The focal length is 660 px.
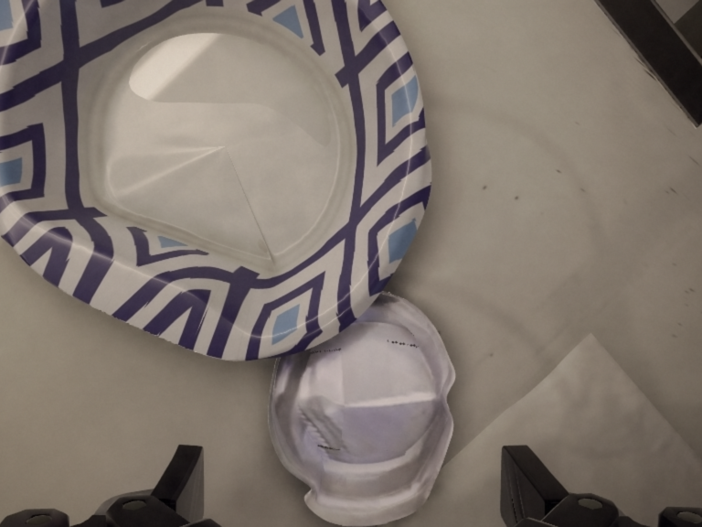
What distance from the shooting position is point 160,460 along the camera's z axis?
259mm

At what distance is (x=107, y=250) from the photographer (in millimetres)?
215

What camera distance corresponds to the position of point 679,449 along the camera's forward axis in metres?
0.28

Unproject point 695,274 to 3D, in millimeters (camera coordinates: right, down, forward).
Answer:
(140, 5, 274)

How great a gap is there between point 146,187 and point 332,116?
7.5 centimetres

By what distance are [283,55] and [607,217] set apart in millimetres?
142

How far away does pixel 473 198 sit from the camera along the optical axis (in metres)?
0.26

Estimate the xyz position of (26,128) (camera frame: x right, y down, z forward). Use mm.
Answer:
(-108, -45, 214)

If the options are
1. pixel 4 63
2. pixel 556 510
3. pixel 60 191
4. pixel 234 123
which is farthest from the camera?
pixel 234 123

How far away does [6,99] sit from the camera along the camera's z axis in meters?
0.21

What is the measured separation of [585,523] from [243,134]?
0.576ft

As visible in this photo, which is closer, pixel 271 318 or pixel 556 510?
pixel 556 510

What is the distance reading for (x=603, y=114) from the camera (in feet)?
0.86

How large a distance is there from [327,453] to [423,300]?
0.07 meters

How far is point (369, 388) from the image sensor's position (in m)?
0.25

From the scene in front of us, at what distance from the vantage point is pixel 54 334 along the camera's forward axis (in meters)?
0.25

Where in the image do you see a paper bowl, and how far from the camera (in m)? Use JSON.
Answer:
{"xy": [62, 97], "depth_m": 0.225}

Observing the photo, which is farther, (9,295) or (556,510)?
(9,295)

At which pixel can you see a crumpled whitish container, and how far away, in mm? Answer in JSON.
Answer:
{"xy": [410, 422], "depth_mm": 252}
